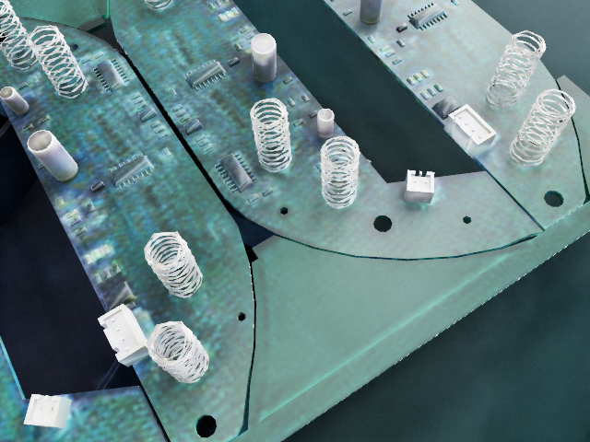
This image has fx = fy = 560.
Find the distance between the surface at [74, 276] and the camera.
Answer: About 7.1 in
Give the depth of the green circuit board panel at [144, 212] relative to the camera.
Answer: About 5.5 in
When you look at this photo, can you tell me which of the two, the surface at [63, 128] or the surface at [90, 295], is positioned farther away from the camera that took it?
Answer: The surface at [90, 295]
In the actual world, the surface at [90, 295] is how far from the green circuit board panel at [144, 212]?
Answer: About 2.1 in
